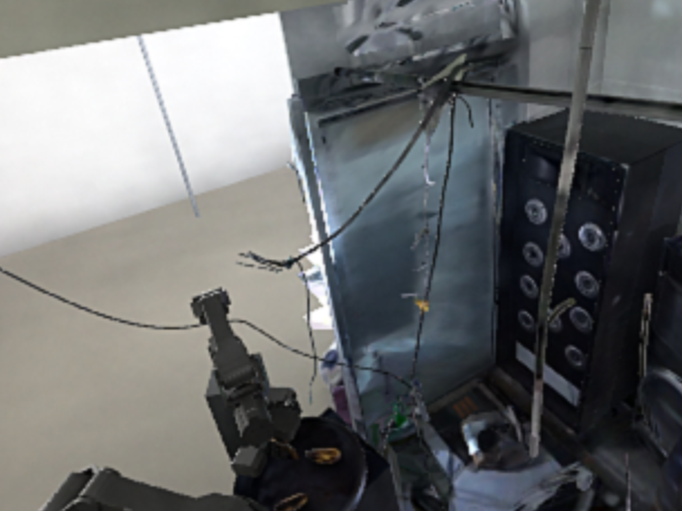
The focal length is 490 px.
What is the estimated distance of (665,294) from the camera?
1445 mm

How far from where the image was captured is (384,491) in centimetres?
119.1

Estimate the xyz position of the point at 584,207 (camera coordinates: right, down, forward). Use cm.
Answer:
(80.2, -15.8, 152.1)

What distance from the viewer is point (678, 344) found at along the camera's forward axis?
144.5 cm

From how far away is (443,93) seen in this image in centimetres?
101.4

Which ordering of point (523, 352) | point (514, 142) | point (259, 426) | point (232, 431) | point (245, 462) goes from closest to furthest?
point (259, 426), point (245, 462), point (232, 431), point (514, 142), point (523, 352)

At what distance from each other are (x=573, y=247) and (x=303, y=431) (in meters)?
1.062

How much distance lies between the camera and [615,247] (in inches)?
55.95

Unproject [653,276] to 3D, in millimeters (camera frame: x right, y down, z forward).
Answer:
(1099, 72, 1629)

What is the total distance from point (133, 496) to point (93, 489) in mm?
54

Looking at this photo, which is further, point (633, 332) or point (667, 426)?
point (633, 332)

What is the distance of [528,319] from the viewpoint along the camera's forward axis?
197.2 centimetres

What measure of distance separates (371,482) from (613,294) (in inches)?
38.77

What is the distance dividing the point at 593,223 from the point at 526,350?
0.749m

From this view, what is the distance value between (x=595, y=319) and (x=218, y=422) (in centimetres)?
121.5

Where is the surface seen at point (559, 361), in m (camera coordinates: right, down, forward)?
(0.868, 0.410, 1.884)

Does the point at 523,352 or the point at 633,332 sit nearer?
the point at 633,332

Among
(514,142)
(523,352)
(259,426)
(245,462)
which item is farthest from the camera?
(523,352)

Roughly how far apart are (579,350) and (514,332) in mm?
352

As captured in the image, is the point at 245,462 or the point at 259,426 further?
the point at 245,462

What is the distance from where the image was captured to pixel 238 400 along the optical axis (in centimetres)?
93.9

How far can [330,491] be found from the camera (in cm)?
111.4

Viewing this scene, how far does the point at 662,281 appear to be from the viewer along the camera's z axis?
1456mm
